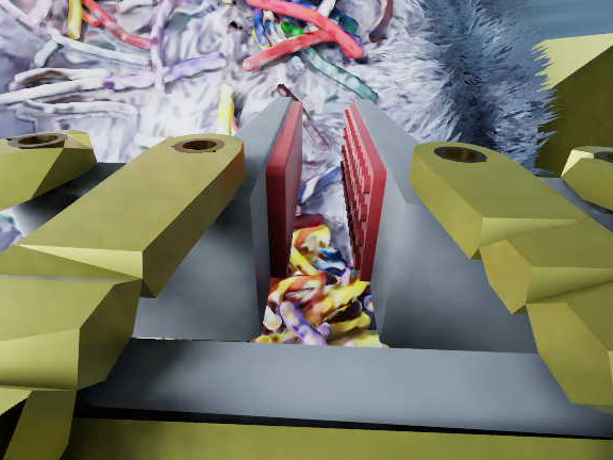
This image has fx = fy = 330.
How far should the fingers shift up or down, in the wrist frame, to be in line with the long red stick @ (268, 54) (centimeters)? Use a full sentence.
Looking through the wrist camera, the vertical separation between the gripper's forward line and the long red stick @ (268, 54) is 1.6 centimeters up.
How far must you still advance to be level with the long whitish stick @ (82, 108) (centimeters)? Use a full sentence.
The approach-axis offset between the TCP and the long whitish stick @ (82, 108) is 10.6 centimeters.
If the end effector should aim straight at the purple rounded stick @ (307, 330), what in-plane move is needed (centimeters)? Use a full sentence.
You point straight at the purple rounded stick @ (307, 330) after moving 0.6 centimeters left and 9.5 centimeters down.
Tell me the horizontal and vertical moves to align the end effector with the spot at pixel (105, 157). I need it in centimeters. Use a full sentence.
Aligning the claw with the spot at pixel (105, 157) in the end effector's frame takes 13.2 centimeters left and 3.8 centimeters down.
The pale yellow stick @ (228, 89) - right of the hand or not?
no
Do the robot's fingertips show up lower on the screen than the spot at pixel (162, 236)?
No.
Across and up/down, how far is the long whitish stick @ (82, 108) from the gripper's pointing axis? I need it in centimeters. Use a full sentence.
The alignment correction needed for the long whitish stick @ (82, 108) in the gripper frame is 14.4 centimeters left and 1.2 centimeters down.
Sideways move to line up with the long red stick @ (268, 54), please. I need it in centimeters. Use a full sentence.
In the left-right direction, the long red stick @ (268, 54) is displaced from the claw by 3.2 centimeters left.
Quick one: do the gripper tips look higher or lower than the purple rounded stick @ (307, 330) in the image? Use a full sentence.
The gripper tips are higher in the image.
